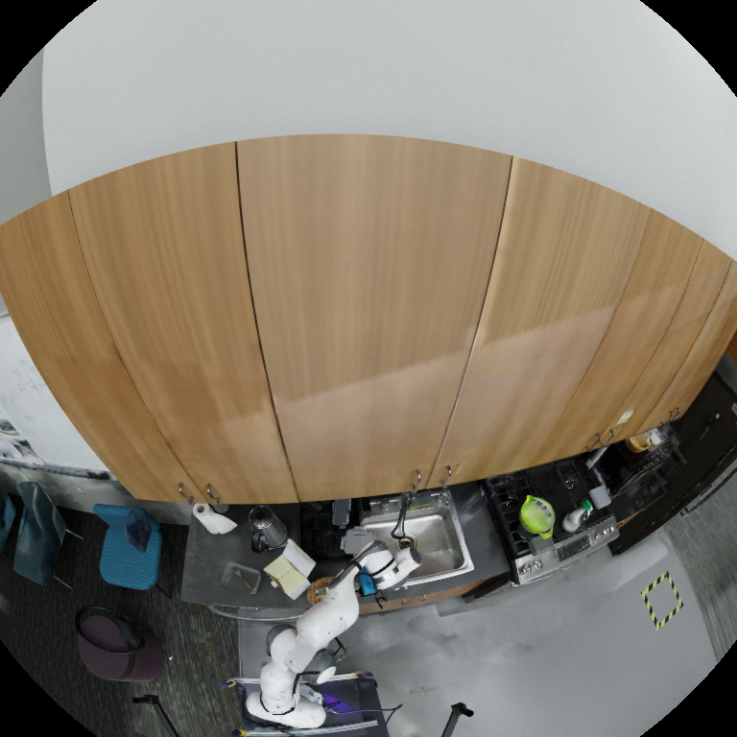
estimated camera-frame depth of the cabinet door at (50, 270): 38.7cm
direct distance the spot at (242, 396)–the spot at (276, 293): 27.4cm
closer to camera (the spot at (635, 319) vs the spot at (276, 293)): the spot at (276, 293)
